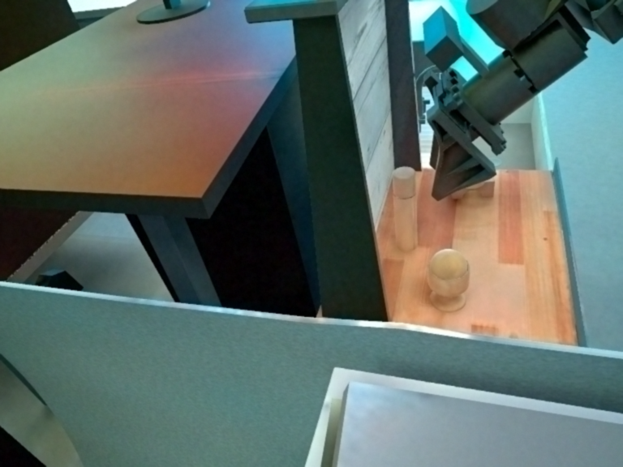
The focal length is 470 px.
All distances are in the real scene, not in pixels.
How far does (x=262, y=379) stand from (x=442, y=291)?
0.737 feet

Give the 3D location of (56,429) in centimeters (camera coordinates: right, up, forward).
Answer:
(-62.8, -48.2, 115.1)

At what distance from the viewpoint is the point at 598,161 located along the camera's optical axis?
5.342ft

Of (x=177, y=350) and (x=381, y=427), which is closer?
(x=381, y=427)

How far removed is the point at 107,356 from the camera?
1.771 feet

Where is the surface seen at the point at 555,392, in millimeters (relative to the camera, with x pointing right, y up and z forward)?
(179, -116, 343)

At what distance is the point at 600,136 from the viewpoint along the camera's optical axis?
174.4 centimetres

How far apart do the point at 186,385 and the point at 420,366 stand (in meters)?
0.294

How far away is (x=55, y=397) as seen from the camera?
69.0 centimetres

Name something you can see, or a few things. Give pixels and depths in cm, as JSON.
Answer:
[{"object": "short cylinder", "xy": [401, 176], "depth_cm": 58.2}, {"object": "tall cylinder", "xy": [401, 210], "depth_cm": 60.7}]

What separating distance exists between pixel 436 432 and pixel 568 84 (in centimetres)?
226.4

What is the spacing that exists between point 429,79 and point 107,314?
0.426 meters

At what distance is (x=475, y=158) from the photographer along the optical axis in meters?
0.490

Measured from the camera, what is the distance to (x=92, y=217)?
1.883 m

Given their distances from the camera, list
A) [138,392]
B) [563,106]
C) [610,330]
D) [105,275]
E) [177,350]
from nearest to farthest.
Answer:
[177,350], [138,392], [610,330], [105,275], [563,106]

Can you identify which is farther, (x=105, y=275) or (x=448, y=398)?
(x=105, y=275)

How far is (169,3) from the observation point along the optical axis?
1.226 meters

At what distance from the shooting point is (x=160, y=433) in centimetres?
65.7
